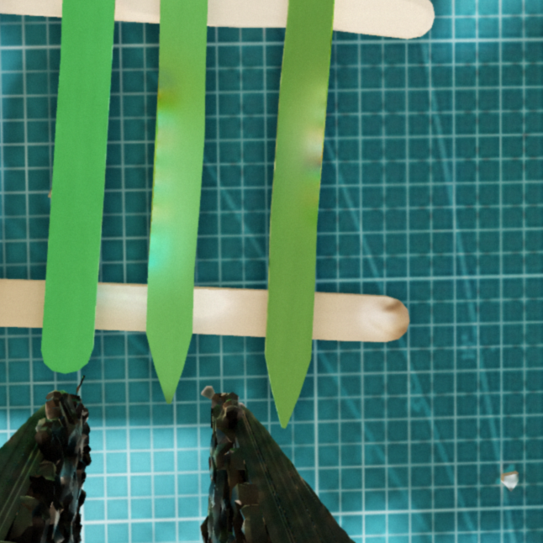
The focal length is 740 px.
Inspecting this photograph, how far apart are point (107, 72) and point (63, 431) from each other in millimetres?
85

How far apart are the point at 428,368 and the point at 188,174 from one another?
0.066 m

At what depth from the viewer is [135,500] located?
16.0 cm

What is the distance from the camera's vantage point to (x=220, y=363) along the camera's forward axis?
15.9cm

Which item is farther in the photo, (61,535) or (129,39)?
(129,39)

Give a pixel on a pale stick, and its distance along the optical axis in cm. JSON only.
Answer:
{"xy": [382, 16], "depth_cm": 15.2}

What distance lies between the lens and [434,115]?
15.9 cm

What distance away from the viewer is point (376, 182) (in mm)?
159

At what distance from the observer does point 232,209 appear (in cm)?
15.5

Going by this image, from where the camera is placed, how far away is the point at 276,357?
156mm

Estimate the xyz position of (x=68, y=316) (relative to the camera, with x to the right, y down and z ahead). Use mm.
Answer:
(-41, 9, 149)

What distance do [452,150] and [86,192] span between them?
7.7 cm

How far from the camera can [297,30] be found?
148mm

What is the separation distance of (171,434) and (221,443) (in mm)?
75

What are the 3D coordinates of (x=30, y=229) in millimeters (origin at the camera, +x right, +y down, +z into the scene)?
(-50, -8, 149)

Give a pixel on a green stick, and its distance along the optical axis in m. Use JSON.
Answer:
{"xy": [83, 108], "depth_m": 0.144}

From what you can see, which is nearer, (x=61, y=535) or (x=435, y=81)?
(x=61, y=535)

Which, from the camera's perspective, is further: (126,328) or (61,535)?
(126,328)

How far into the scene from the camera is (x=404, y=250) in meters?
0.162
